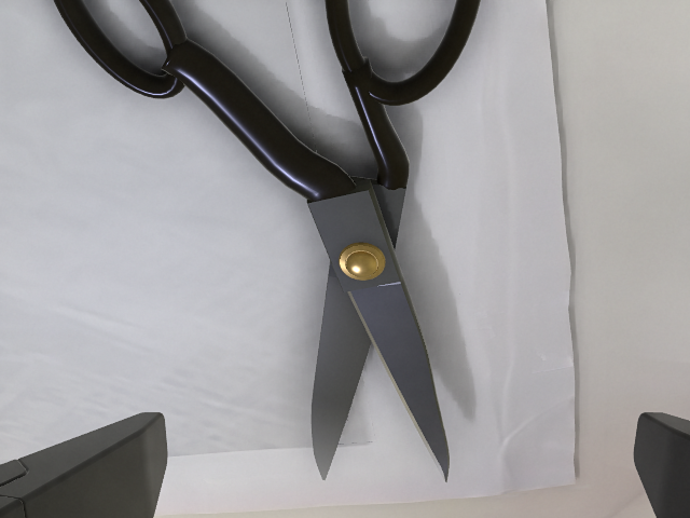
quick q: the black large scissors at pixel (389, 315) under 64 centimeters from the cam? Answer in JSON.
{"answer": true}
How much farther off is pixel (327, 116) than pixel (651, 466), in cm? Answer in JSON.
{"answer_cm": 14.8}
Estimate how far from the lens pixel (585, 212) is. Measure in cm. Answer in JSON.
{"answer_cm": 32.4}
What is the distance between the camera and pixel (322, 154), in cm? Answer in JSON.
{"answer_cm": 30.2}
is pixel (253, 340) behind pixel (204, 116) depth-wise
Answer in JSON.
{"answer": true}
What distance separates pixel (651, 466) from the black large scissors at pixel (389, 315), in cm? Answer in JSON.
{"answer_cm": 19.1}
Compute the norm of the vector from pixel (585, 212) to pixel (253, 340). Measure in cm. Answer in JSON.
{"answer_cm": 15.1}
